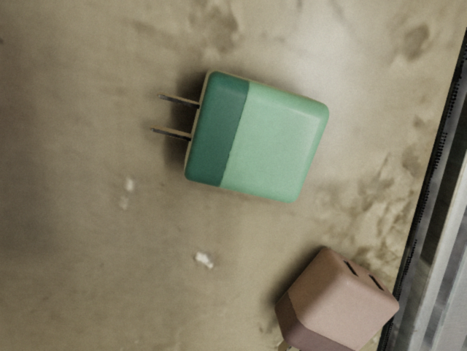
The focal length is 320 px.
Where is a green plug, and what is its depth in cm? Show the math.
Pixel: (252, 142)
Edges: (218, 187), (250, 79)
Size in the image = √((250 − 218)² + (187 − 79)²) = 113 px
Physical size ≈ 4.0 cm
Distance from the camera = focal length × physical size / size in the image = 320 × 4.0 / 113 = 11.3 cm
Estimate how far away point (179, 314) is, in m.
0.172
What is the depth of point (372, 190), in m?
0.158
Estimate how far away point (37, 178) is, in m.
0.137
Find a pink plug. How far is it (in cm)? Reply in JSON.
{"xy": [309, 319], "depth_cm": 15.0}
